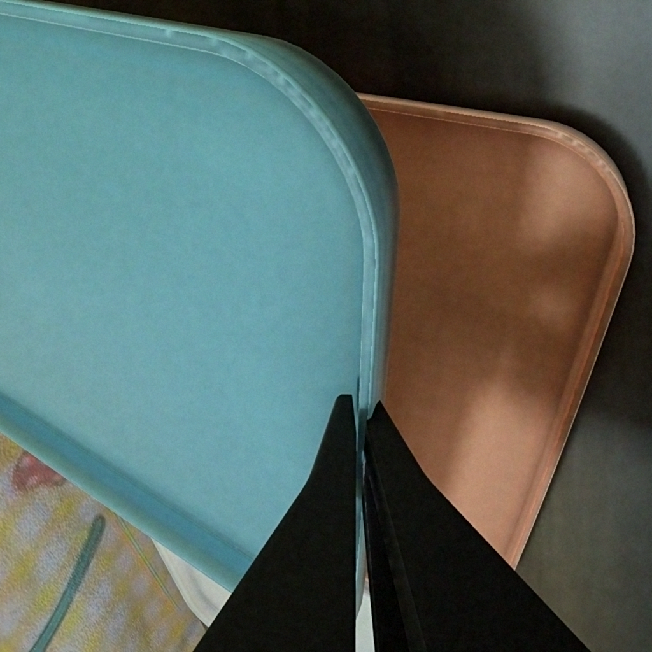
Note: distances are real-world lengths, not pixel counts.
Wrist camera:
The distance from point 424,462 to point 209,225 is 15.5 centimeters.
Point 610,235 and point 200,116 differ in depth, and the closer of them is point 200,116.
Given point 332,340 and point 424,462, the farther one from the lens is point 424,462.
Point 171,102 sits 10.6 centimeters from the camera.
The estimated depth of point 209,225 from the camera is 12.1 centimeters.
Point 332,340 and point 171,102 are 6.0 centimeters apart.
